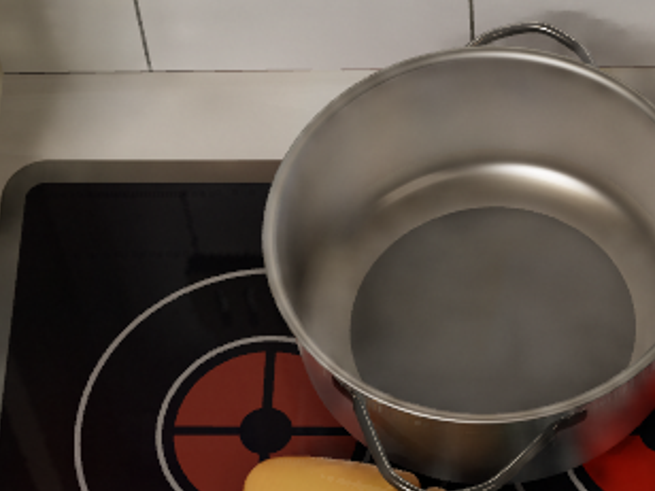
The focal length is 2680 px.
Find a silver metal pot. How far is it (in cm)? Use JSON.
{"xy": [490, 211], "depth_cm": 78.0}
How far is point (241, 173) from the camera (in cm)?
79.0
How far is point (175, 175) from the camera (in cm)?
79.0
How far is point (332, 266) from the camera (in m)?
0.77
